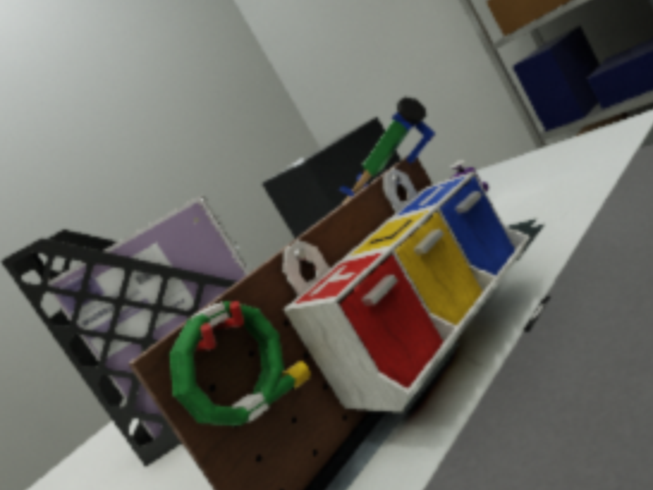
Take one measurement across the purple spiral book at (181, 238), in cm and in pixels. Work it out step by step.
True size ≈ 8.7 cm
Edge pixels: (175, 267), (190, 200)
Apparent size = √((190 − 175)² + (267 − 200)²) = 69 px
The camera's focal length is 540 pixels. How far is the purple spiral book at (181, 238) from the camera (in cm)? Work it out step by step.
Depth = focal length × true size ÷ apparent size = 540 × 8.7 ÷ 69 = 68.1 cm
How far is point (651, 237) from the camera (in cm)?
55.5
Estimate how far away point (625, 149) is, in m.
0.849
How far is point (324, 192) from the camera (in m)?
1.104
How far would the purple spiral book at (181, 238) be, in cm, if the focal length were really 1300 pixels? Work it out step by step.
Depth = focal length × true size ÷ apparent size = 1300 × 8.7 ÷ 69 = 163.9 cm
